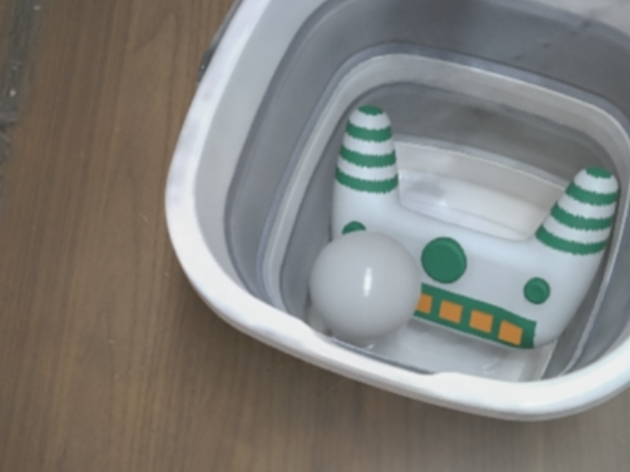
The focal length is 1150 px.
Prompt: How far away does the white light bulb at pixel [370, 302] sit from the point where this was shot (cm)?
Response: It's roughly 58.7 cm from the lens.

Prompt: Relative to the spot at [491, 414], how far back does the spot at [314, 54] sit (cm)?
Response: I'd say 13.4 cm.

Prompt: From the camera, how far is the spot at [94, 156] (cm)?
Response: About 75.4 cm.

Prompt: What's the camera depth reading for the spot at [11, 202] (cm)?
Response: Roughly 74.6 cm from the viewpoint.

Prompt: Looking at this photo, what's the depth of the spot at [121, 402] (cm)?
Response: Roughly 68.6 cm from the viewpoint.

Prompt: What depth would a depth sensor at the camera report for the spot at [395, 123] (cm)?
Response: The camera is 68.9 cm from the spot at [395, 123].

Prompt: does the spot at [98, 374] exceed 30 cm in distance from the camera
(yes/no)
Response: yes

